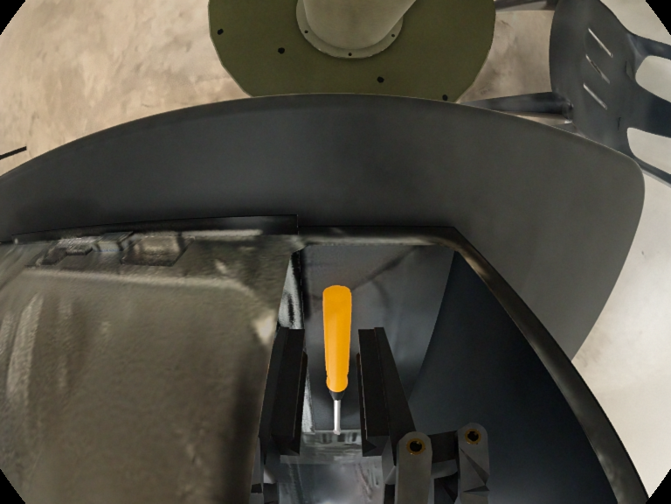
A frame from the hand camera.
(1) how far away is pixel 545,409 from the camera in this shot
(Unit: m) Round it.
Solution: 0.06
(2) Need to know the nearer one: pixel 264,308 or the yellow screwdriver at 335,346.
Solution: pixel 264,308
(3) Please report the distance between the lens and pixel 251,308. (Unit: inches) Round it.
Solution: 3
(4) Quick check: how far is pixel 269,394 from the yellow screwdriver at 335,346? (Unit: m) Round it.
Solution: 0.07
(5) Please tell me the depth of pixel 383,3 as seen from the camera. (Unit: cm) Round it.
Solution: 20
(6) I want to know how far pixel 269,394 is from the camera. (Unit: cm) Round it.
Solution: 9
